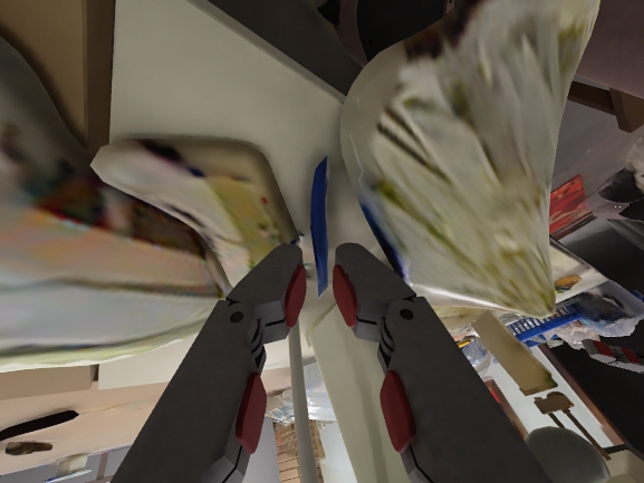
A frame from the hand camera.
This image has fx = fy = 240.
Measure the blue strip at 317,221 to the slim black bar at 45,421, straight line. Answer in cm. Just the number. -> 59.6
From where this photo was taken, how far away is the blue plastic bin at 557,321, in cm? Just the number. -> 79.3
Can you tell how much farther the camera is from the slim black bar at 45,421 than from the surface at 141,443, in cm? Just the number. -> 30.9
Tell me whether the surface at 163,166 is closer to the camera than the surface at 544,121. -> Yes
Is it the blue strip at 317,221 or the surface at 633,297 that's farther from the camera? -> surface at 633,297
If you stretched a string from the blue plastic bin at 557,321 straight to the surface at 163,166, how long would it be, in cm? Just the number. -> 110.6
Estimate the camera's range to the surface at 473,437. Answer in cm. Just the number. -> 7.3
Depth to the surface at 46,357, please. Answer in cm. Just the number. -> 12.1
